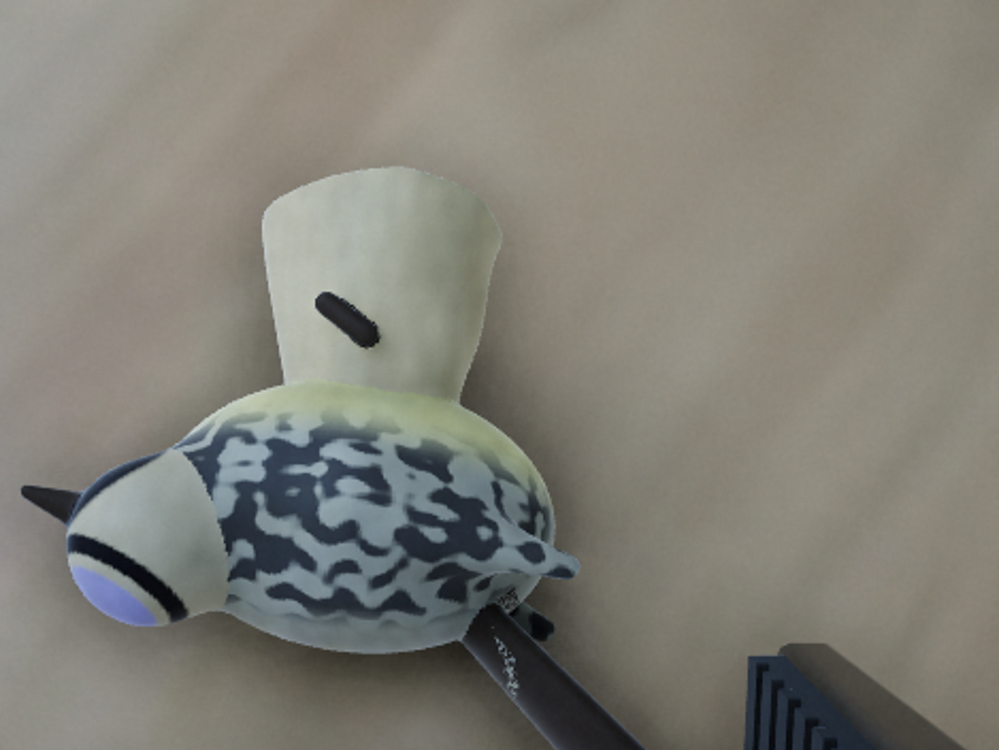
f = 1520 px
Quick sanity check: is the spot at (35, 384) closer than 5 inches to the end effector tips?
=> yep
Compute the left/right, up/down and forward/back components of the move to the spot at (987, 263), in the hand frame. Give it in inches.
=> 3.2 inches to the right / 1.5 inches up / 2.0 inches forward
